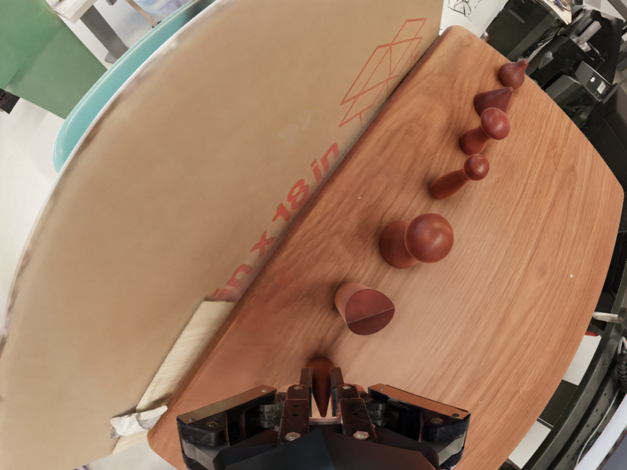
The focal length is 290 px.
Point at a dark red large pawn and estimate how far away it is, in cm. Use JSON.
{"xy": [432, 234], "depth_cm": 15.1}
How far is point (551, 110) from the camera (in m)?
0.240
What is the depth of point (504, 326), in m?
0.216
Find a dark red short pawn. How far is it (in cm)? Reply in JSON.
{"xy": [498, 127], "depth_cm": 17.7}
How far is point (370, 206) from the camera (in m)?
0.226
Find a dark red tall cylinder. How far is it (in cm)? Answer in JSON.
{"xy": [363, 315], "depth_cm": 14.4}
